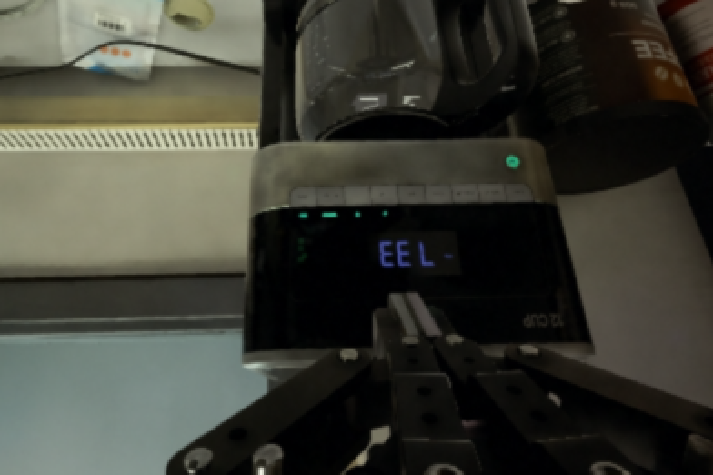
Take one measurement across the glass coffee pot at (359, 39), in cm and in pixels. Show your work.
Real size ≈ 18.3 cm
Edge pixels: (294, 49), (534, 43)
Size in pixels = √((534 − 294)² + (49 − 43)²) = 240 px
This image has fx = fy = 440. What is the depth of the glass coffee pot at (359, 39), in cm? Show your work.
Depth = focal length × real size / size in pixels = 440 × 18.3 / 240 = 33.5 cm
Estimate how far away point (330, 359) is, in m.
0.119
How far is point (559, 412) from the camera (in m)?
0.087
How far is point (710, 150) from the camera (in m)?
0.515
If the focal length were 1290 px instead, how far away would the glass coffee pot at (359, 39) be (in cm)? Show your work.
Depth = focal length × real size / size in pixels = 1290 × 18.3 / 240 = 98.4 cm
